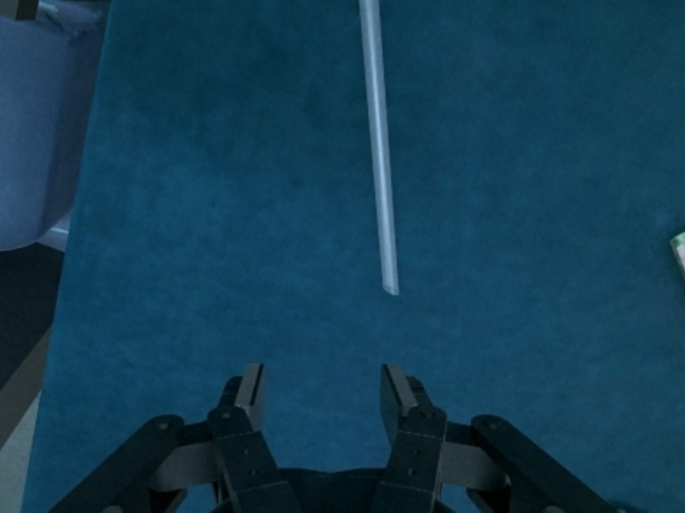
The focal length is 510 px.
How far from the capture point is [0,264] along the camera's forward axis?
607 mm

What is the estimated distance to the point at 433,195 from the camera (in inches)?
13.35

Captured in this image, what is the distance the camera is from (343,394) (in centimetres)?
40.5

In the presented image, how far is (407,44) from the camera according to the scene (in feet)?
0.98

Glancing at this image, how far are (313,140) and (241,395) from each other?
186mm

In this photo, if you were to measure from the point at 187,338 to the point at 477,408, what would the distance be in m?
0.24

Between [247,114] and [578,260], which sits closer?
[247,114]

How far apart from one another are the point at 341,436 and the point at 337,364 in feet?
0.24

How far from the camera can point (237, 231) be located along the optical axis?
1.110 feet

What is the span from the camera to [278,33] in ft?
0.95

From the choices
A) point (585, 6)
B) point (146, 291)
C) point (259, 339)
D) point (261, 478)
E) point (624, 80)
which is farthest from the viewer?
point (259, 339)

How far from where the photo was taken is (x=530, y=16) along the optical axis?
29.7cm

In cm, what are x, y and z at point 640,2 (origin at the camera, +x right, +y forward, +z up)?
(16.6, 29.9, 14.3)

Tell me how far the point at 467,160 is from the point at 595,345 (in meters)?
0.19

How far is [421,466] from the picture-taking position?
0.421 ft

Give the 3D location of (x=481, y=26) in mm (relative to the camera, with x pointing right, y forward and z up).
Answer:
(78, 297, 131)

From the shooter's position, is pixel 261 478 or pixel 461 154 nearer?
pixel 261 478
